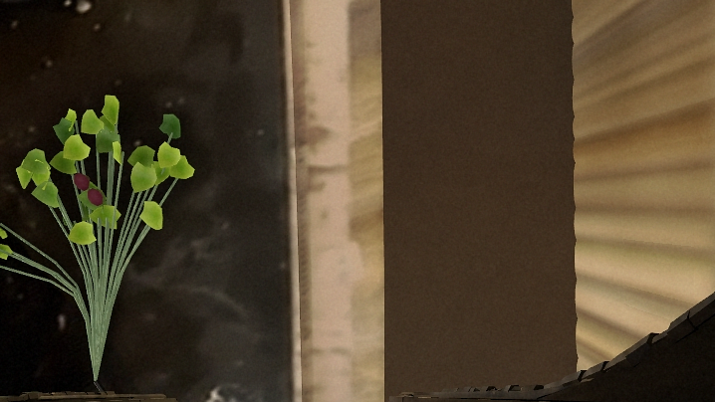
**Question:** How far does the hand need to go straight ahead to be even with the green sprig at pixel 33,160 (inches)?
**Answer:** 5.8 in

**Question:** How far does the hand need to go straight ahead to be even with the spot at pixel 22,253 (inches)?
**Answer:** 5.7 in

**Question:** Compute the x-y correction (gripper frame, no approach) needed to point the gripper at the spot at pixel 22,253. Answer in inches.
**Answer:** 3.8 in left, 2.7 in down

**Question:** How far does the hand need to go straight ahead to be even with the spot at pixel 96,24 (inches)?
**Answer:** 7.0 in

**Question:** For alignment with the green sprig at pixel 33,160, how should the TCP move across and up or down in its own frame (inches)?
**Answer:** 3.5 in left, 1.4 in down

